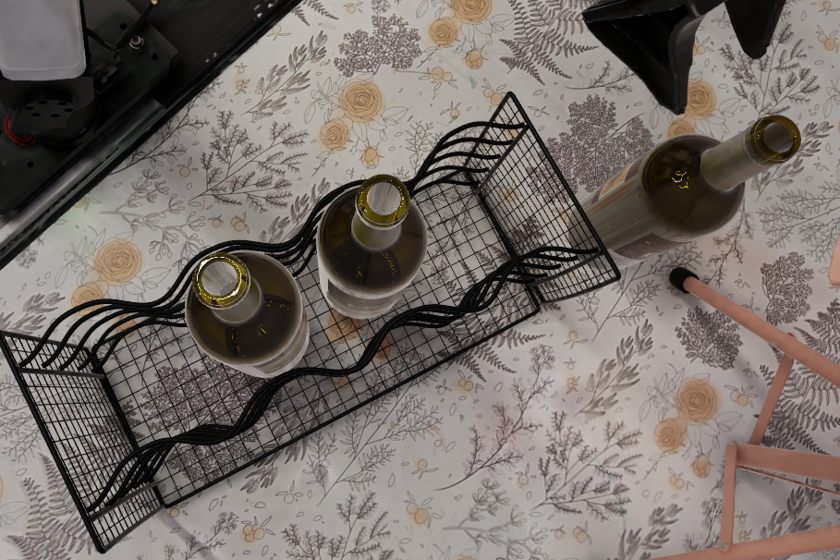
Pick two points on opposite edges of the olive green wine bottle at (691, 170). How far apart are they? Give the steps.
True size ≈ 7.2 cm
Endpoints: (671, 137), (724, 226)
Size in the image = √((724 - 671)² + (226 - 137)²) = 104 px
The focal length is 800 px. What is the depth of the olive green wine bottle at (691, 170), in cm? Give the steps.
Depth = focal length · true size / size in the image = 800 · 7.2 / 104 = 55.4 cm
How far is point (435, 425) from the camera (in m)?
0.703
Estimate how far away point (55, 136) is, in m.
0.664
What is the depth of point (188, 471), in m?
0.676
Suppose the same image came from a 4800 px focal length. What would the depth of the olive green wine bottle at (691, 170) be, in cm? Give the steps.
Depth = focal length · true size / size in the image = 4800 · 7.2 / 104 = 332.3 cm
